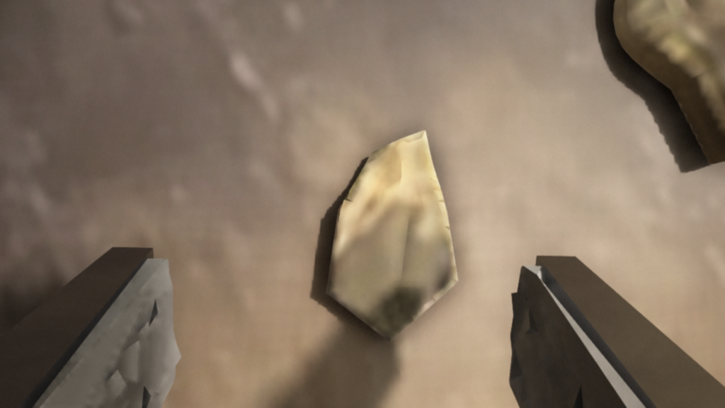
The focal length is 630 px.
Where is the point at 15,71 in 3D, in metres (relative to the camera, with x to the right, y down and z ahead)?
(-0.063, -0.024, 0.114)

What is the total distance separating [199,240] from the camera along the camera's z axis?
4.43 inches

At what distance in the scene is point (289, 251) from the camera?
0.113 metres

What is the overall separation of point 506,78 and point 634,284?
4.5 centimetres

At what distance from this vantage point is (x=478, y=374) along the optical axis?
0.369ft

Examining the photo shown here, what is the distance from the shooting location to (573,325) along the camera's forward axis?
55 millimetres

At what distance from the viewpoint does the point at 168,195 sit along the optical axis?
4.45 inches

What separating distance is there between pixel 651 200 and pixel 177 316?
0.090 m

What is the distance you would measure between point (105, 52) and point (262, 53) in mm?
29

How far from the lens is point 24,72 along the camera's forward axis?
11.4 centimetres

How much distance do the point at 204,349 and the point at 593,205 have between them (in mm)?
76

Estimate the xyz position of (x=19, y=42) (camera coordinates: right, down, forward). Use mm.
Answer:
(-63, -29, 114)

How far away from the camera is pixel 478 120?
0.117 metres

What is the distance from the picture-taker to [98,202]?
11.2 centimetres

